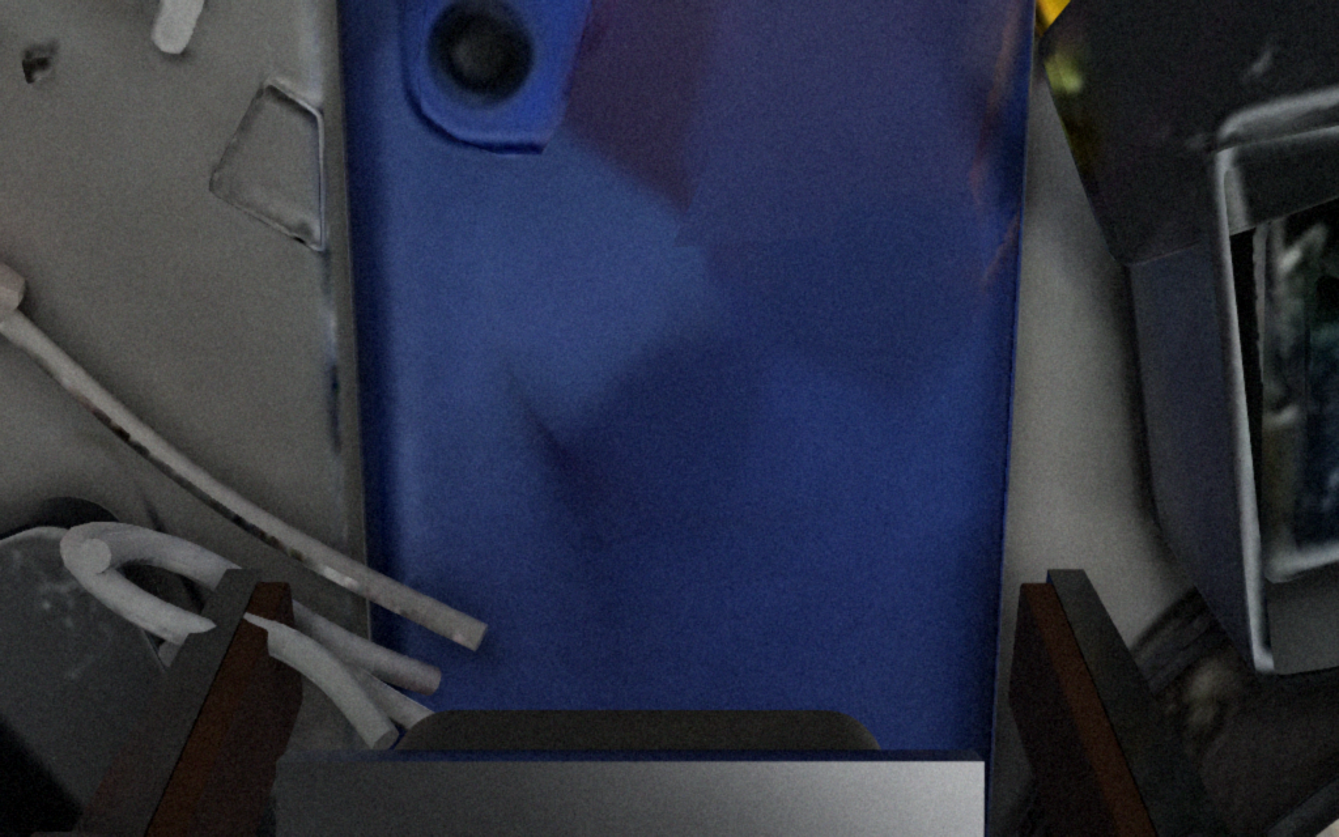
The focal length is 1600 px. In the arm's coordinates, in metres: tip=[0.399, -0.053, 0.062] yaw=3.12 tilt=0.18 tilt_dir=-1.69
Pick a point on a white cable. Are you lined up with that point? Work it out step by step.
White cable: pixel (111, 413)
Spot straight below the gripper: (653, 580)
Gap right in the image ≈ -0.062 m
Gap up in the image ≈ 0.020 m
Image right, in the arm's axes = (cos(yaw), sin(yaw)) = (cos(3.12), sin(3.12)) = (-1.000, 0.022)
Image up, in the arm's axes = (-sin(yaw), cos(yaw)) = (-0.022, -1.000)
Move = gap right * image right + gap up * image up = -0.062 * (-1.000, 0.022) + 0.020 * (-0.022, -1.000) = (0.062, -0.021) m
New position = tip + move = (0.399, -0.053) + (0.062, -0.021) = (0.461, -0.074) m
Distance to move = sqrt(0.062^2 + (-0.021)^2) = 0.065 m
Lined up (within 0.02 m)? 0.065 >= 0.02, so no
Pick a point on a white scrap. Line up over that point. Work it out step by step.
White scrap: pixel (169, 37)
Spot straight below the gripper: (653, 580)
Gap right in the image ≈ -0.053 m
Gap up in the image ≈ 0.062 m
Image right, in the arm's axes = (cos(yaw), sin(yaw)) = (cos(3.12), sin(3.12)) = (-1.000, 0.022)
Image up, in the arm's axes = (-sin(yaw), cos(yaw)) = (-0.022, -1.000)
Move = gap right * image right + gap up * image up = -0.053 * (-1.000, 0.022) + 0.062 * (-0.022, -1.000) = (0.052, -0.063) m
New position = tip + move = (0.399, -0.053) + (0.052, -0.063) = (0.451, -0.116) m
Distance to move = sqrt(0.052^2 + (-0.063)^2) = 0.082 m
Lined up to begin with (within 0.02 m)? 0.082 >= 0.02, so no
